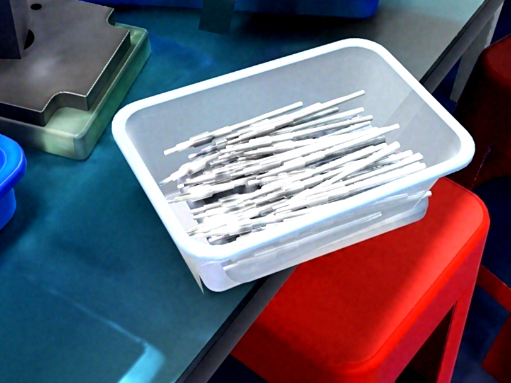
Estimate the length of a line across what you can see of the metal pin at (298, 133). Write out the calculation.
Real span ≈ 10.3 cm
Endpoints: (220, 152), (372, 117)
Span in the image = √((372 − 220)² + (152 − 117)²) = 156 px
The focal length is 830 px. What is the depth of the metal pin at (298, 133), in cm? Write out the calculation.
Distance = focal length × real span ÷ span in the image = 830 × 10.3 ÷ 156 = 54.8 cm
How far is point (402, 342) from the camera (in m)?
0.841
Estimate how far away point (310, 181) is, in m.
0.501
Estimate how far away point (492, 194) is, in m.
1.600
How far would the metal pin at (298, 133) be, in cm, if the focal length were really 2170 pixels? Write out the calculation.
Distance = focal length × real span ÷ span in the image = 2170 × 10.3 ÷ 156 = 143.3 cm
